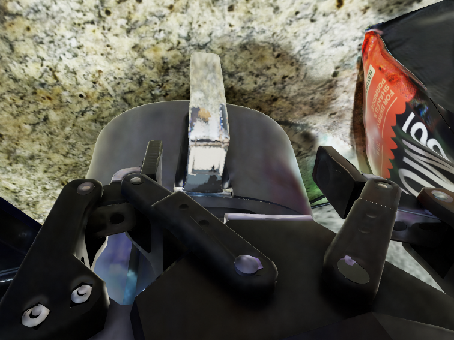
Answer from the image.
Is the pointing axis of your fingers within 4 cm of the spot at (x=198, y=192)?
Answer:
No.
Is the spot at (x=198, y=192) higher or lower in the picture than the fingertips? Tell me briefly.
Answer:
In the picture, the spot at (x=198, y=192) appears lower than the fingertips.
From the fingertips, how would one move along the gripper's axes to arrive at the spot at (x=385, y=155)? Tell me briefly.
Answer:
19.7 cm right, 7.4 cm down and 13.1 cm forward, gripper frame.
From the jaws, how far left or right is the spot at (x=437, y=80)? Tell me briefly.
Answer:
For the spot at (x=437, y=80): 18.4 cm right.
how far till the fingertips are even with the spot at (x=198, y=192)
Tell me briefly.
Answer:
Around 4.1 cm forward.
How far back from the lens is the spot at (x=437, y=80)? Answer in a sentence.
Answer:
It's roughly 23.7 cm from the lens.
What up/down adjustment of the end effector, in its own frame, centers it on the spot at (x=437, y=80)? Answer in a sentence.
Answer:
The TCP, moving up or down in the gripper's frame to center on the spot at (x=437, y=80), needs to go 2.4 cm up.
